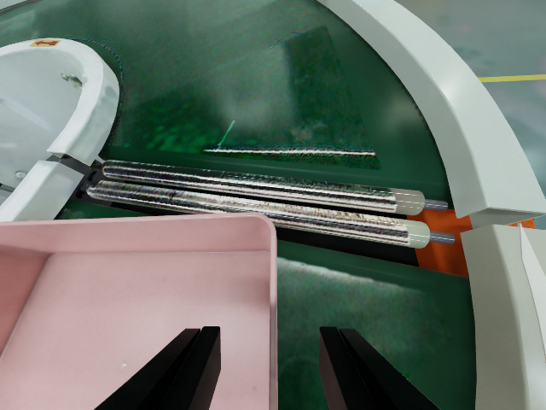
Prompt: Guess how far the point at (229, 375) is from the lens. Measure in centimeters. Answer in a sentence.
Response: The z-distance from the camera to the point at (229, 375) is 15.6 cm.

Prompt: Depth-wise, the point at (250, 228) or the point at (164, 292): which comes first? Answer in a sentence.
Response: Comparing the point at (250, 228) with the point at (164, 292), the nearer to the camera is the point at (250, 228).

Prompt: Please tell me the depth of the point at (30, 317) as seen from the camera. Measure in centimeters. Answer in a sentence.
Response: Judging by eye, the point at (30, 317) is 19.4 cm from the camera.

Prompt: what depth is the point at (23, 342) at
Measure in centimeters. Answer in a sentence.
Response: The point at (23, 342) appears at a camera distance of 18.5 cm.

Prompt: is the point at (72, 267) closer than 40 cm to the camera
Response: yes

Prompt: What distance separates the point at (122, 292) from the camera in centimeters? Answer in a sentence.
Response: Looking through the camera, the point at (122, 292) is about 19.4 cm away.

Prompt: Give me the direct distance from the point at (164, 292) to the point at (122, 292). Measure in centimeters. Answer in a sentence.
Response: The Euclidean distance from the point at (164, 292) to the point at (122, 292) measures 5.0 cm.

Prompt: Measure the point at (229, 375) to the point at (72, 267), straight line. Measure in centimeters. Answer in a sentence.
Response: Going straight from the point at (229, 375) to the point at (72, 267) covers 22.6 cm.

